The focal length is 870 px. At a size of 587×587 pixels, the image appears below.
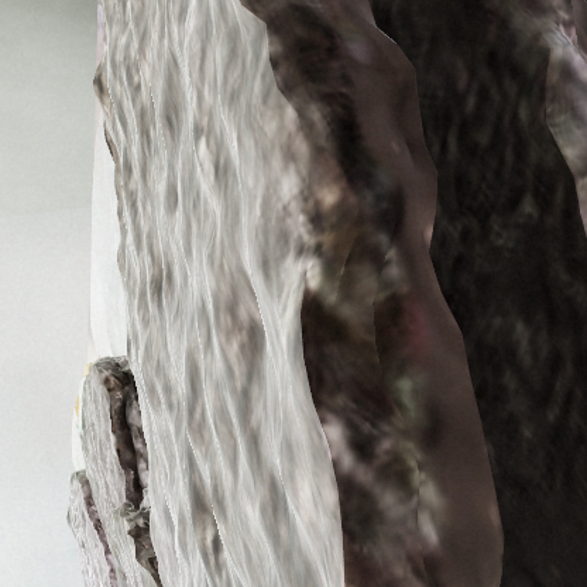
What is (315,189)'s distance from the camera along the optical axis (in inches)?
2.82

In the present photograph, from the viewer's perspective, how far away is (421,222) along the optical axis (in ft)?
0.23

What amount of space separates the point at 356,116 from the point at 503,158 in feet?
0.10

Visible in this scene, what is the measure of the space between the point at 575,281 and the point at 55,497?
1.98m

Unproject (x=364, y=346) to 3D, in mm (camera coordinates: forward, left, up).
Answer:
(69, -6, -4)

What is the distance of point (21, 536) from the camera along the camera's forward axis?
1.88m

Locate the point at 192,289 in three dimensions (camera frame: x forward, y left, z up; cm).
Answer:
(13.9, 1.6, 0.1)

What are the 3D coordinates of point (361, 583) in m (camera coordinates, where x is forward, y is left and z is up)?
(0.068, -0.005, -0.022)

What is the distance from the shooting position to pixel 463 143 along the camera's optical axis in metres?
0.10

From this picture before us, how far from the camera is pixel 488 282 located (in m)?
0.10

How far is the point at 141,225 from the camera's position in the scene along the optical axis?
19.2 cm

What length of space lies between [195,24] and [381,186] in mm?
49

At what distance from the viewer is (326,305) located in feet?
0.22

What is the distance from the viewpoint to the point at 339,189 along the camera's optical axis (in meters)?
0.07

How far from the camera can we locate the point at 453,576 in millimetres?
68

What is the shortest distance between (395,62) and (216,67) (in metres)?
0.03

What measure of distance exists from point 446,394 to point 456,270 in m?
0.04
